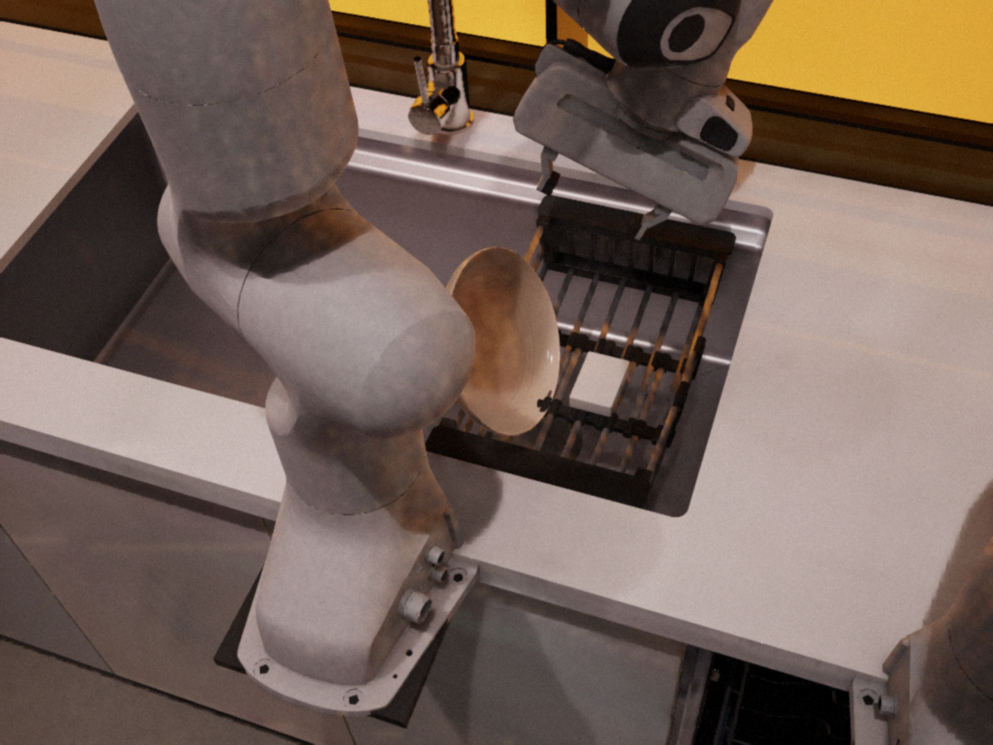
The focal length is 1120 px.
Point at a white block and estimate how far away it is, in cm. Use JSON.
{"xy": [608, 377], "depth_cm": 116.6}
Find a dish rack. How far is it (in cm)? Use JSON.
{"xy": [585, 477], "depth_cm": 102.0}
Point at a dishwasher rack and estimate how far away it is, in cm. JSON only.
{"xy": [734, 668], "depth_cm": 105.6}
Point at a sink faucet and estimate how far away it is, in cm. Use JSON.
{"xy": [447, 111], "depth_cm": 123.6}
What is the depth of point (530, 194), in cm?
128.0
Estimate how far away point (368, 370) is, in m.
0.631
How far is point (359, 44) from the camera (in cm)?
141.6
